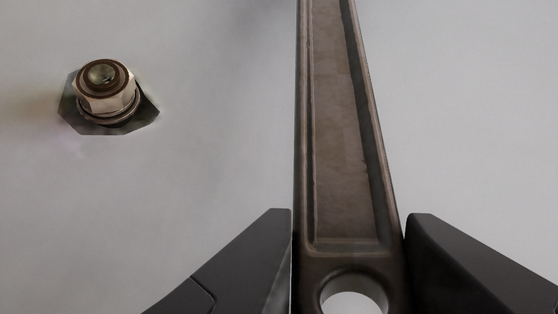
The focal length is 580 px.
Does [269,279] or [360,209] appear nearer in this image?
[269,279]

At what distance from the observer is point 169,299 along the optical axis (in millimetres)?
66

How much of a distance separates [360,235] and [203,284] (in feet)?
0.14

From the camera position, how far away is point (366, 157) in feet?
0.40

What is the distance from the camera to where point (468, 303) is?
0.249 feet

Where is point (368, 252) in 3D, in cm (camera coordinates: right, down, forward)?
(1.6, 1.7, 10.3)

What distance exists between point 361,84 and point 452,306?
7.0 cm

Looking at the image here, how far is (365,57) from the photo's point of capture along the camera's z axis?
0.484ft

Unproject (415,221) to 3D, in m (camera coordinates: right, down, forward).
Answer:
(0.023, 0.011, 0.099)

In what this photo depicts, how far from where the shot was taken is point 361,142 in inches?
4.97

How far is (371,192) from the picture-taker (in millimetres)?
115

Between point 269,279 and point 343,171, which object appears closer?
point 269,279

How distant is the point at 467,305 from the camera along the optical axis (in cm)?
7.6

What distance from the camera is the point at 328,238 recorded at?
0.11 meters

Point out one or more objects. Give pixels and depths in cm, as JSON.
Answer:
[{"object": "wall bolt", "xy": [118, 119], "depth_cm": 17.8}, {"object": "dark adjustable wrench", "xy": [337, 225], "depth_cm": 10.9}, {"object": "nut", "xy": [126, 87], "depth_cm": 17.3}]

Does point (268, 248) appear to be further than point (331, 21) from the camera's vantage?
No

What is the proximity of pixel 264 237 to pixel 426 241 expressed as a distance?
0.083 ft

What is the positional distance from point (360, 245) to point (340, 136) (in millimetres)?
30
